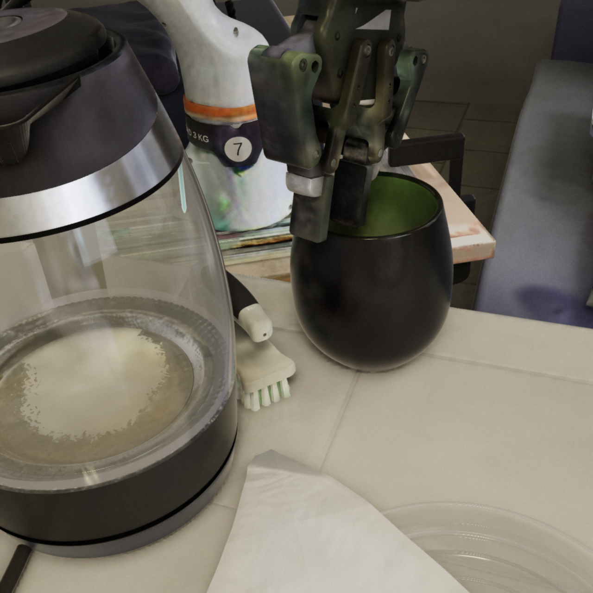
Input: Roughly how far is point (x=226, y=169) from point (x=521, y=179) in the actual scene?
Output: 40.9 inches.
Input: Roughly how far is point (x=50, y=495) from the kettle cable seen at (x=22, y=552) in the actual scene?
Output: 2.5 inches.
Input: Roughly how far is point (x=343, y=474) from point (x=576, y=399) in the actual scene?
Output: 6.1 inches.
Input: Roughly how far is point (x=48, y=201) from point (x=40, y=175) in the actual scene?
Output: 0.4 inches.
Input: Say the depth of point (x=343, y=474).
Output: 16.6 inches.
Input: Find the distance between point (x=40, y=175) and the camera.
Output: 10.8 inches.
